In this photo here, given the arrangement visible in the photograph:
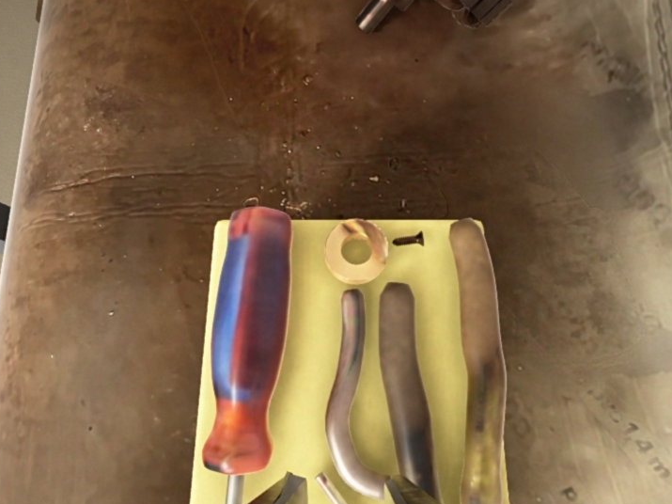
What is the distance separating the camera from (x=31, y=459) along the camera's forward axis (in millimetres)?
239

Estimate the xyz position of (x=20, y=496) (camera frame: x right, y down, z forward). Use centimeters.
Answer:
(-17.8, 13.8, 23.5)

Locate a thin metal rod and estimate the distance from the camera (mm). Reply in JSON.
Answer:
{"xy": [321, 480], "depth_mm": 155}

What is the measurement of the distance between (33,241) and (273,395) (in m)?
0.221

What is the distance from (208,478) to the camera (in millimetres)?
160

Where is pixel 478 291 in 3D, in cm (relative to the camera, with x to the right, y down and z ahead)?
(5.8, 1.6, 15.9)

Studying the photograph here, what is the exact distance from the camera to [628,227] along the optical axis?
24.8cm

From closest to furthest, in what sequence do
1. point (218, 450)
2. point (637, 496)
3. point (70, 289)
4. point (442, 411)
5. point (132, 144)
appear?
point (218, 450) < point (442, 411) < point (637, 496) < point (70, 289) < point (132, 144)

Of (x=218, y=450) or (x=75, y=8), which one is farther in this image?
(x=75, y=8)

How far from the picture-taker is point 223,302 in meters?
0.151

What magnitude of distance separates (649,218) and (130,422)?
333mm

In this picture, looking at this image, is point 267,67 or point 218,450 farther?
point 267,67

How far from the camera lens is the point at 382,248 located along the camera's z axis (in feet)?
0.560

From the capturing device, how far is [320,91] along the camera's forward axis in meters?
0.296

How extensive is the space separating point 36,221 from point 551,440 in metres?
0.362

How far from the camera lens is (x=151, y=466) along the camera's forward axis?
0.755 feet

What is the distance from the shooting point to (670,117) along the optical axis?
0.747ft

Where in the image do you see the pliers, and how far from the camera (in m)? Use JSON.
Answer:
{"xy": [465, 237], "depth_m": 0.165}

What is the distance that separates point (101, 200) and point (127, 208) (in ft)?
0.067
